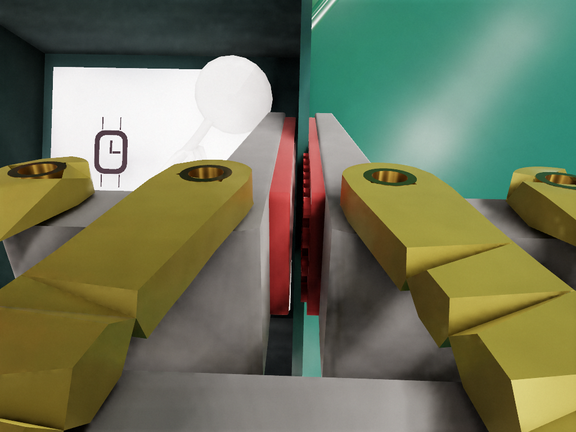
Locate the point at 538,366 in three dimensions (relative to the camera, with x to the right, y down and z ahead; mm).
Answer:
(12, 7, 19)

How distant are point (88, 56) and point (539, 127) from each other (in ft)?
0.635

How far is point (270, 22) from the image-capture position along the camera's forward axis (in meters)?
0.126

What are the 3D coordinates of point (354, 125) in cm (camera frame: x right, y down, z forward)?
(3.0, -4.1, 17.8)

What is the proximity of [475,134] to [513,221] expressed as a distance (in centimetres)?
14.8

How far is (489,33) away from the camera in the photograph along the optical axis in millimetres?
177

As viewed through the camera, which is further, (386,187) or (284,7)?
(284,7)

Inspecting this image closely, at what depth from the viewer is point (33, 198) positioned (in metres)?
0.041

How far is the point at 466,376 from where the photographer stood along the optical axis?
0.023 meters

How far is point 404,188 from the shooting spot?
4.2cm

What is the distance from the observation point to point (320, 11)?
17.8 cm

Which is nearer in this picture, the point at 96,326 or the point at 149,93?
the point at 96,326

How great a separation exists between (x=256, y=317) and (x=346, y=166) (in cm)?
2.9

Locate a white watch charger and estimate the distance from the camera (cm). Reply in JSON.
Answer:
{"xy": [233, 81], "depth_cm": 13.5}

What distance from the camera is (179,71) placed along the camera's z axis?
5.98 inches

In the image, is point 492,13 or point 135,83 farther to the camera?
point 492,13

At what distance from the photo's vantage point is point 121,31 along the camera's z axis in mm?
134

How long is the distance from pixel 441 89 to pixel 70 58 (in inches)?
6.18
